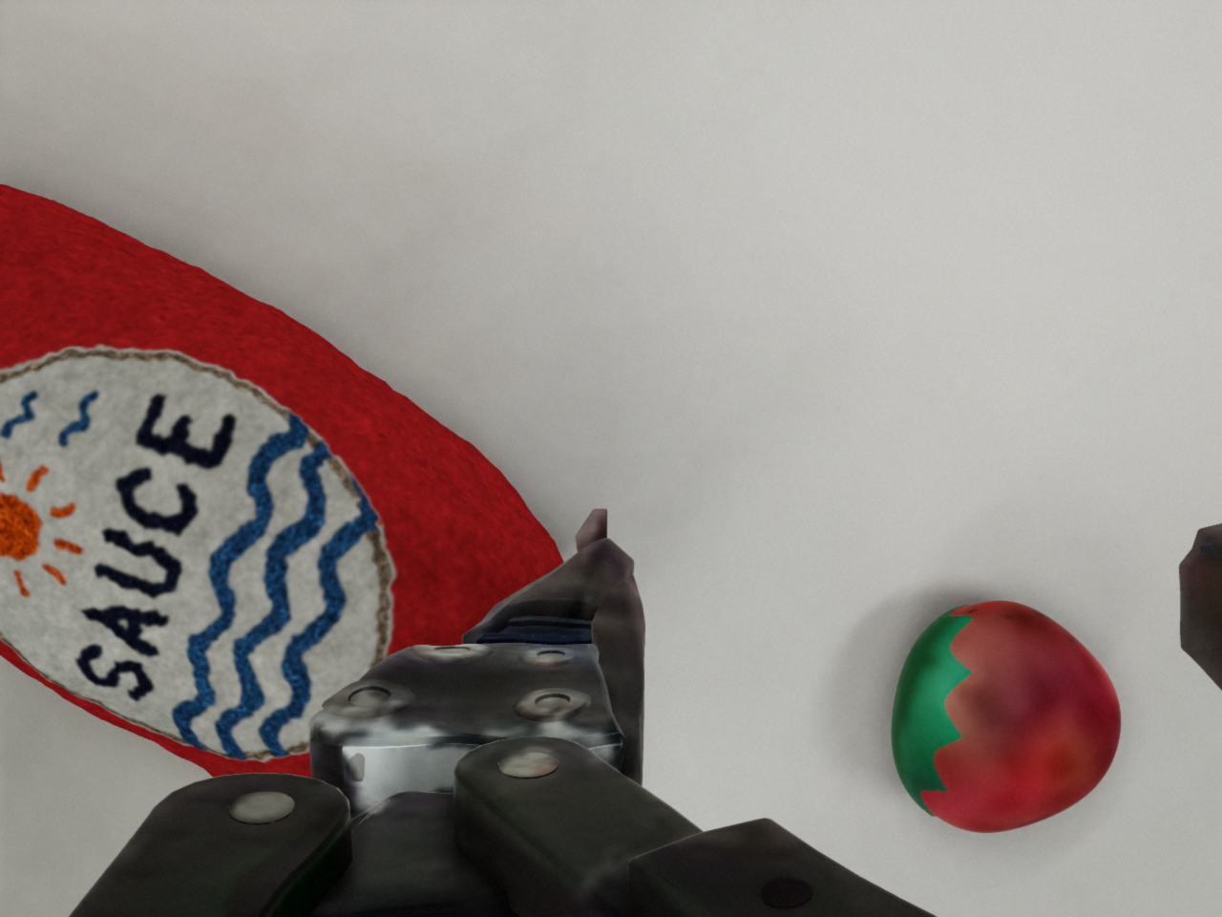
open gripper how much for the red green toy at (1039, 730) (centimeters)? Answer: I'd say 4.3 cm.
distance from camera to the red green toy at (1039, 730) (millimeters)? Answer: Estimated at 273 mm.
